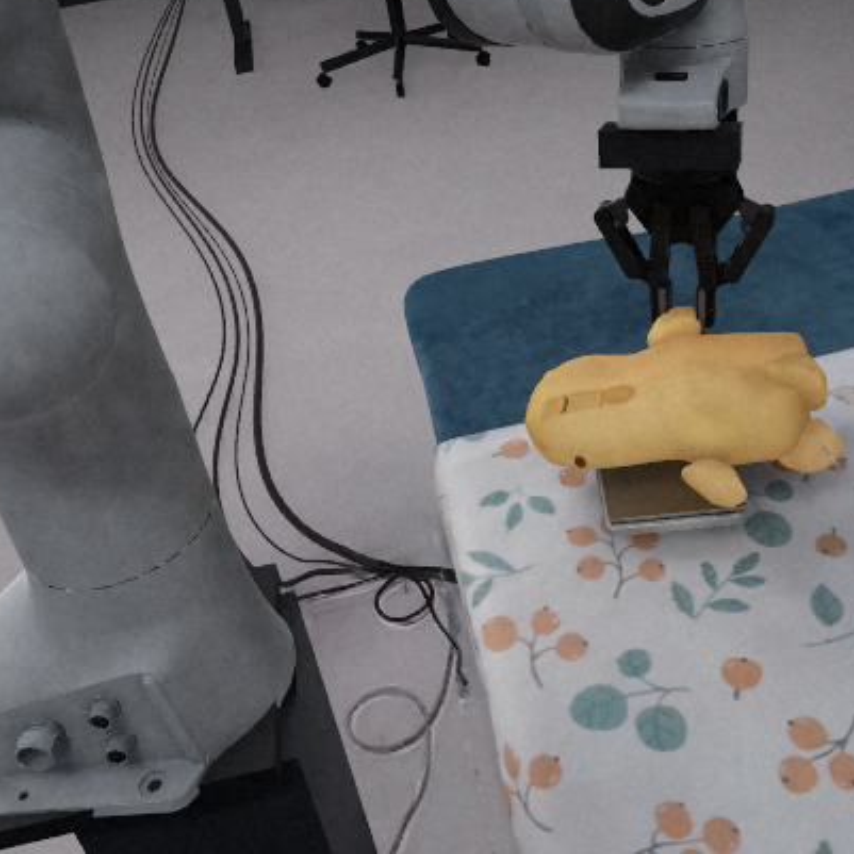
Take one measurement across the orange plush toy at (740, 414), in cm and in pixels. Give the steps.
Actual span ≈ 20.2 cm
Edge pixels: (553, 368), (843, 440)
Span in the image = √((843 - 553)² + (440 - 368)²) = 299 px
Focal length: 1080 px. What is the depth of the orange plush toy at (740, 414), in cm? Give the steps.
Distance from the camera = focal length · actual span / span in the image = 1080 · 20.2 / 299 = 73.0 cm
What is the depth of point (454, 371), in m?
0.97
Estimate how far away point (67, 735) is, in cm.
62.1
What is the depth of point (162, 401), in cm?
56.1
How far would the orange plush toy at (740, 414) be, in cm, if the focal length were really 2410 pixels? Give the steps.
Distance from the camera = focal length · actual span / span in the image = 2410 · 20.2 / 299 = 162.8 cm
